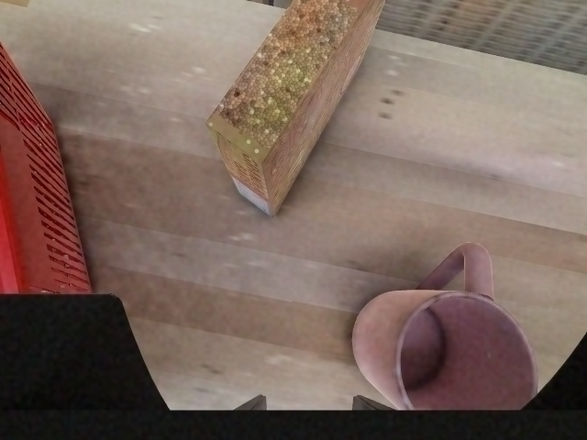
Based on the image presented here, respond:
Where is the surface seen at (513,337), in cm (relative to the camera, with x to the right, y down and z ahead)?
(11.9, 6.4, 19.5)

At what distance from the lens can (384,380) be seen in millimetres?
199

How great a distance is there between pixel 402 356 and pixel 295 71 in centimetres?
21.8

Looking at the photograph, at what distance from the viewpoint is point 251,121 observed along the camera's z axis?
0.18 m

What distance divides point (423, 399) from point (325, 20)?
24.8 cm

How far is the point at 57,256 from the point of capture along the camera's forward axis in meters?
0.21

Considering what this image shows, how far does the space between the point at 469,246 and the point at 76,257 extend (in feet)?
0.87

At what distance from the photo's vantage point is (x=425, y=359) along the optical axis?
0.905 ft

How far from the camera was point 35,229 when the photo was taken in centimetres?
19.2

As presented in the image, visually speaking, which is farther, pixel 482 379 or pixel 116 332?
pixel 482 379

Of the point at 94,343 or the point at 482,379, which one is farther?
the point at 482,379

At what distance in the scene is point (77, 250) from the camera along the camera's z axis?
263 millimetres

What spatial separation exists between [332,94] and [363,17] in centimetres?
6.2

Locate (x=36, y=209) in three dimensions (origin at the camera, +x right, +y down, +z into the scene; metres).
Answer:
(-0.144, -0.006, 0.201)

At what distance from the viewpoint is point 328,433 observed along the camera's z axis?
0.02 metres

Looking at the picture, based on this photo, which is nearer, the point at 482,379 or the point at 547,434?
the point at 547,434

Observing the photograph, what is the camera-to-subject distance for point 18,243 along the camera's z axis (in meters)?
0.15
